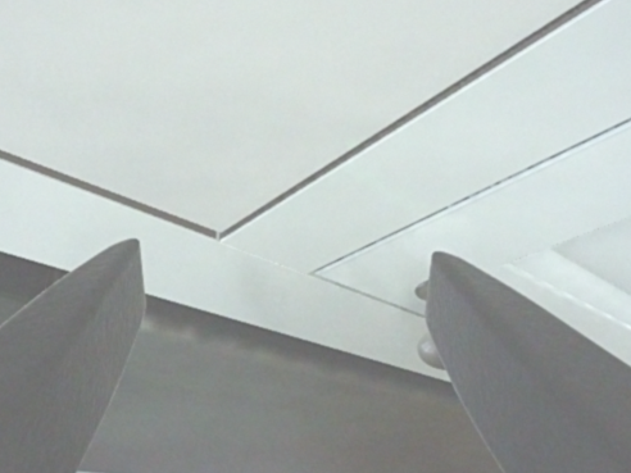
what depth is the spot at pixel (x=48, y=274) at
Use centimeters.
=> ~22.9 cm.
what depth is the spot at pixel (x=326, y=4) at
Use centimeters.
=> ~11.2 cm.
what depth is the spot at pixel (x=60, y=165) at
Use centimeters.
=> ~15.6 cm.
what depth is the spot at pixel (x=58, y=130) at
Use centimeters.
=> ~14.2 cm.
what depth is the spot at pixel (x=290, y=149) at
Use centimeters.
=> ~15.4 cm.
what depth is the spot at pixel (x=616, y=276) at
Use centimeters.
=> ~25.4 cm.
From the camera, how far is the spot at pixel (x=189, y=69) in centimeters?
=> ~12.6 cm.
